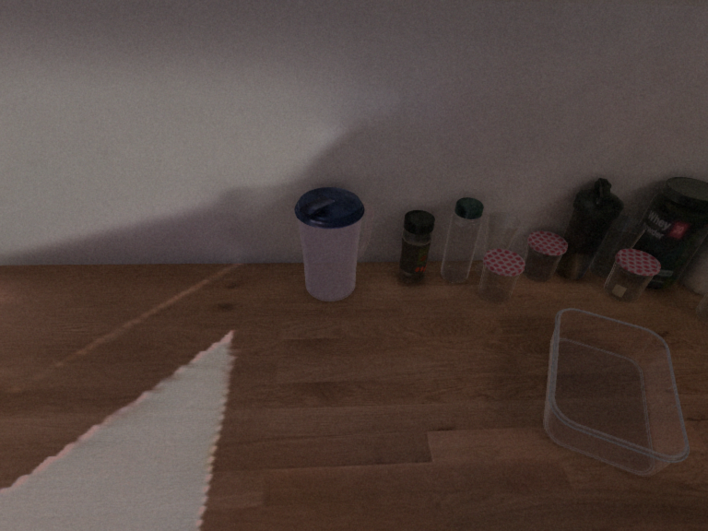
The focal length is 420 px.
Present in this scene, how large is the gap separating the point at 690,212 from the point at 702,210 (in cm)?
2.1

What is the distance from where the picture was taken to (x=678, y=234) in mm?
877

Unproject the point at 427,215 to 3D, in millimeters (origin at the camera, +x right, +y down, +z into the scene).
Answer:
(158, -108, 893)

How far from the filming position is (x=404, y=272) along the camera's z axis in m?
0.948

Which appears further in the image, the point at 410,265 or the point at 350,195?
the point at 410,265

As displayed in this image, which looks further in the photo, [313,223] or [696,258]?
[696,258]

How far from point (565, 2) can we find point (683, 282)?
27.59 inches

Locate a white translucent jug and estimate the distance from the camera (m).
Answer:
(326, 268), 0.846 m

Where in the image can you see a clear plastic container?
(610,363)

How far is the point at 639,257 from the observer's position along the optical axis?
90.9 cm

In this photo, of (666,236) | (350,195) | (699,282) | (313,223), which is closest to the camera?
(313,223)

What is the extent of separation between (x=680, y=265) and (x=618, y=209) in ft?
0.722

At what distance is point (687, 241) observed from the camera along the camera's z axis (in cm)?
88.0

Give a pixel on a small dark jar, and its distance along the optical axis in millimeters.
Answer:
(407, 265), 932 millimeters

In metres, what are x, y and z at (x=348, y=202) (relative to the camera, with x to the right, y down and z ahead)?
(-0.012, -0.124, 0.813)

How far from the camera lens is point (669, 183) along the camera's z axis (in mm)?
883

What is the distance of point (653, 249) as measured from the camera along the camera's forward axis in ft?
3.025

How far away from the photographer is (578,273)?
3.189ft

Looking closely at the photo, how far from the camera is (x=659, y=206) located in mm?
891

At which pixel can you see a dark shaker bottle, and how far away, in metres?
(578,253), 0.938 metres

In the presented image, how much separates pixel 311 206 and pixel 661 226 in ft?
2.466
